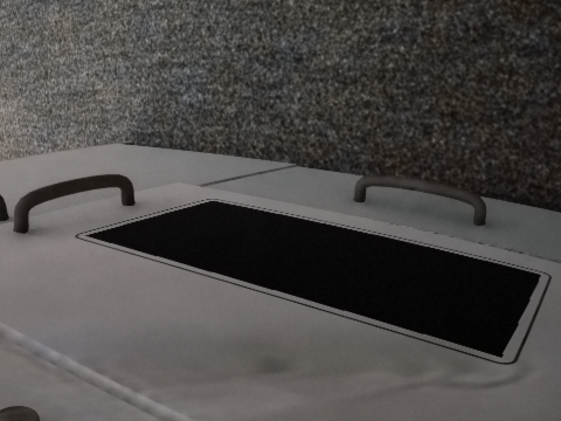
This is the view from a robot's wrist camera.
> Depth check: is the surface at column 331, row 271 in front of the surface at column 123, row 26 from the camera's point of view?
1. No
2. Yes
2
> Which is nearer to the camera, would you say: the surface at column 548, row 146 or the surface at column 295, row 263?
1. the surface at column 295, row 263
2. the surface at column 548, row 146
1
> Is the surface at column 484, row 88 nearer than 10 in to the camera or not?
1. No
2. Yes
1
